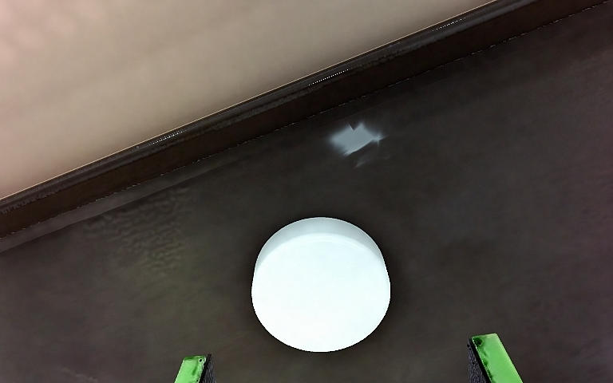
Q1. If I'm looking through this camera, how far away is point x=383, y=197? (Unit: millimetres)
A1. 189 millimetres.

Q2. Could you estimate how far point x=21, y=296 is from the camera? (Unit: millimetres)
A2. 205 millimetres.

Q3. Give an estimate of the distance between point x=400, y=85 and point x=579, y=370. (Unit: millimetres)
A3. 155 millimetres.

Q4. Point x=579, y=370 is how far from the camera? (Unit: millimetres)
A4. 221 millimetres.

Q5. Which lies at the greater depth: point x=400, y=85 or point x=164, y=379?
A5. Point x=164, y=379.

